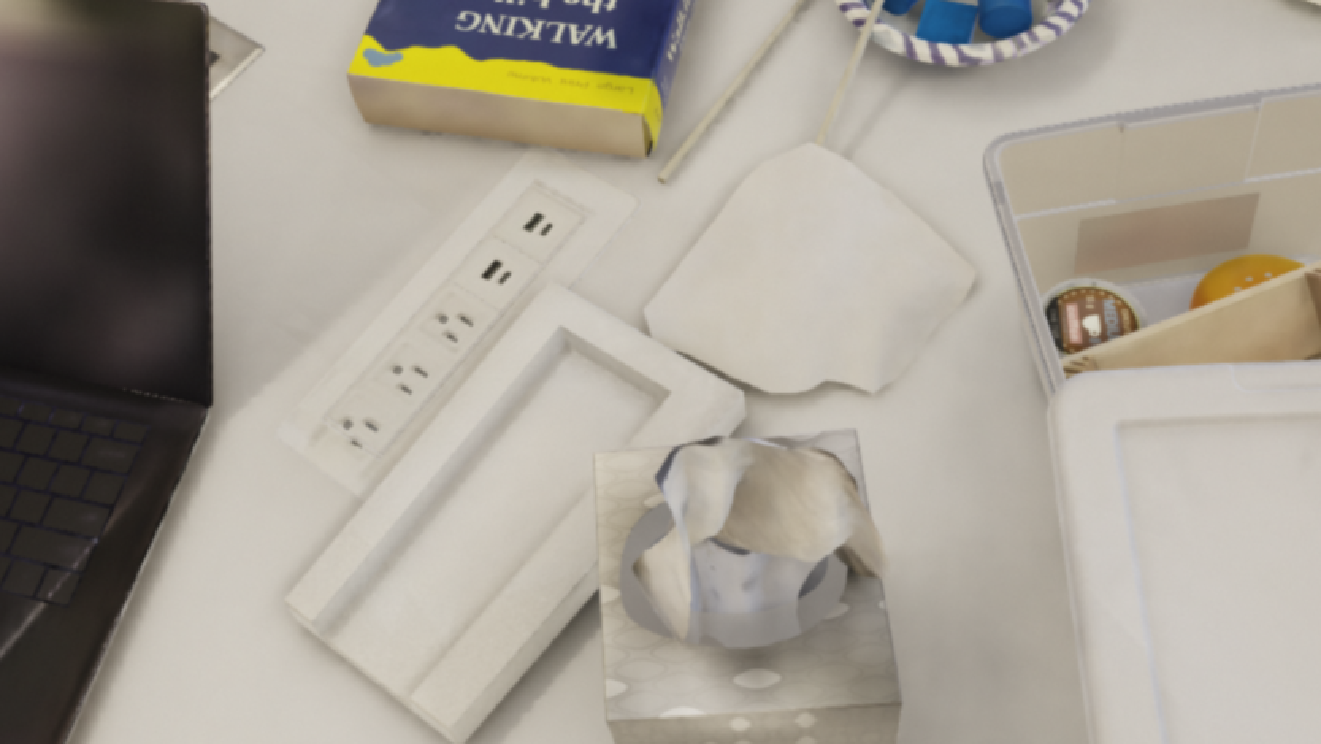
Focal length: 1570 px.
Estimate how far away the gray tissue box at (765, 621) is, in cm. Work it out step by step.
True span: about 11.0 cm
Endpoints: (601, 632), (887, 614)
Span in the image = sqrt((887 - 601)^2 + (632 - 614)^2) = 287 px
Depth = focal length * true span / span in the image = 1570 * 11.0 / 287 = 60.2 cm
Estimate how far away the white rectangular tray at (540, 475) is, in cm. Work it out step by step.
True span: about 21.5 cm
Endpoints: (372, 678), (654, 339)
Span in the image = sqrt((654 - 372)^2 + (678 - 339)^2) = 441 px
Depth = focal length * true span / span in the image = 1570 * 21.5 / 441 = 76.5 cm
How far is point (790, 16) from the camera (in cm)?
94.3
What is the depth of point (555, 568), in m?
0.73
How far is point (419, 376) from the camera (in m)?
0.84
